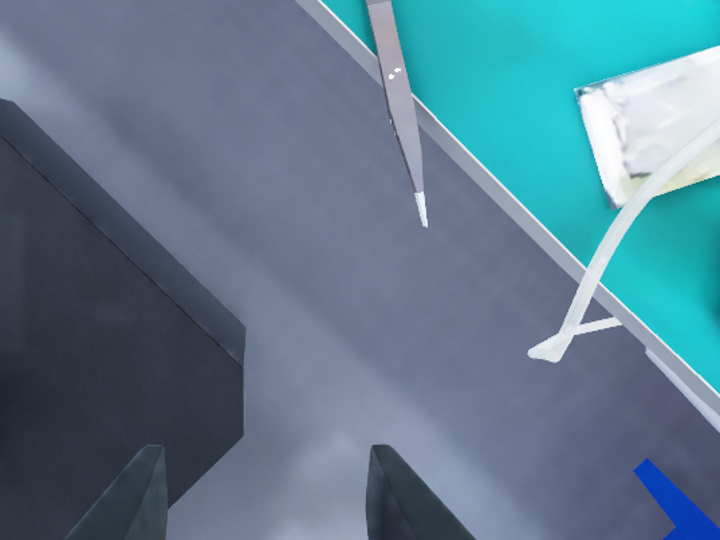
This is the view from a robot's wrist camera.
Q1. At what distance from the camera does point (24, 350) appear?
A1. 77.3 cm from the camera.

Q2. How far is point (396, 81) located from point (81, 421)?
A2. They're about 69.4 cm apart.

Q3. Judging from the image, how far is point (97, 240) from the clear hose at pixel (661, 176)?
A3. Around 65.6 cm, point to point.

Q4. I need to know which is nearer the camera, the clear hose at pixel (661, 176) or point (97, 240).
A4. That would be the clear hose at pixel (661, 176).

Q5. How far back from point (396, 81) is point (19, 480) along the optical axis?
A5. 53.4 cm.

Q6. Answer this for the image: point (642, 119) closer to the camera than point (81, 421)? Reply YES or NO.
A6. YES.

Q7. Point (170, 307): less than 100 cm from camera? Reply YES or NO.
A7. YES.

